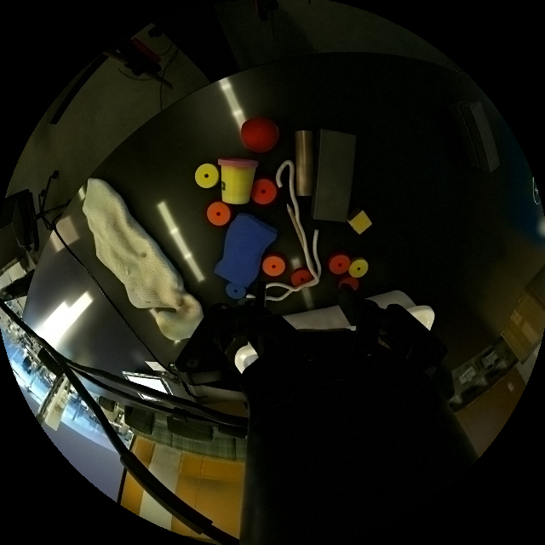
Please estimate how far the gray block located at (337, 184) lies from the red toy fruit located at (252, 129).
About 5.0in.
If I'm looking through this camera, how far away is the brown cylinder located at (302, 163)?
About 8.5in.
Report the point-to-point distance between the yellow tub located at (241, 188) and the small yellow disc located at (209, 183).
About 2.3in.
